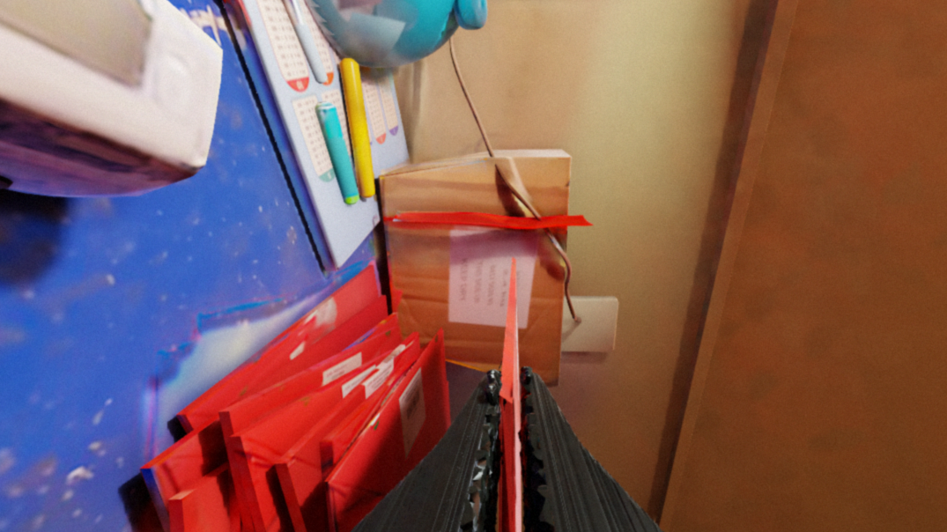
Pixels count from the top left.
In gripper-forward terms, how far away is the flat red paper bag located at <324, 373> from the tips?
9.6 centimeters

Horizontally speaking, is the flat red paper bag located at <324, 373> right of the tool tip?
no

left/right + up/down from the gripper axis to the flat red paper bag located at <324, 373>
left 11.8 centimeters, down 8.2 centimeters

